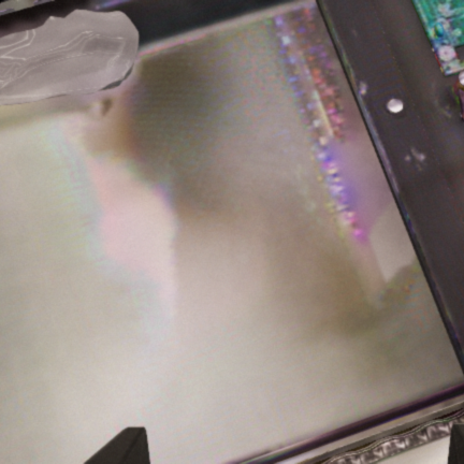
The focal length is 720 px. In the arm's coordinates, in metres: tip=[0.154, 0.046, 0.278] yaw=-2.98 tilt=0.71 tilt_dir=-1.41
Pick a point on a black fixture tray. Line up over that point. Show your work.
Black fixture tray: pixel (395, 59)
Spot straight below the gripper: (298, 436)
Error right in the picture ≈ 0.044 m
Error up in the picture ≈ 0.162 m
Picture right, in the arm's axes = (cos(yaw), sin(yaw)) = (cos(-2.98), sin(-2.98)) = (-0.987, -0.161)
Picture up, in the arm's axes = (-sin(yaw), cos(yaw)) = (0.161, -0.987)
Move = error right * picture right + error up * picture up = 0.044 * (-0.987, -0.161) + 0.162 * (0.161, -0.987) = (-0.017, -0.167) m
Goal = tip + move = (0.154, 0.046) + (-0.017, -0.167) = (0.137, -0.121) m
Distance to move = sqrt((-0.017)^2 + (-0.167)^2) = 0.168 m
Already lined up (within 0.02 m)? 0.168 >= 0.02, so no
